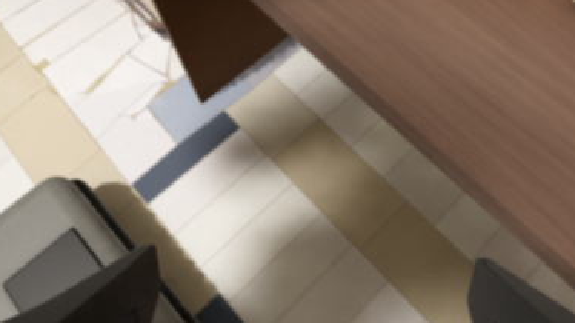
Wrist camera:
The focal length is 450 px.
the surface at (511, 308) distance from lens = 0.091 metres.
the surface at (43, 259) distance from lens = 0.858 metres.
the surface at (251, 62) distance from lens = 1.195 metres.
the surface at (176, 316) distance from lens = 0.855 metres.
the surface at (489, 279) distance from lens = 0.101 metres.
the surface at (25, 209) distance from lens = 0.896 metres.
